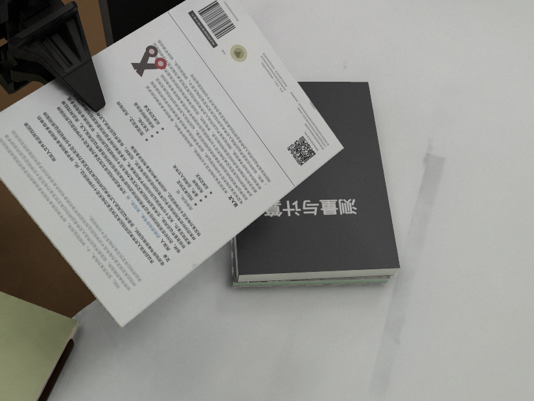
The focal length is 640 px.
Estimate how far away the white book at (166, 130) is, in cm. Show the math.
Real size ~ 25.5 cm
Edge pixels: (42, 231), (271, 46)
Apparent size = sqrt((271 - 42)**2 + (231 - 46)**2) = 294 px
Distance = focal length * real size / apparent size = 640 * 25.5 / 294 = 55.5 cm
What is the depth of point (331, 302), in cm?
73.6
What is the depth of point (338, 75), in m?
0.861
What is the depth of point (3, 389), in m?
0.635
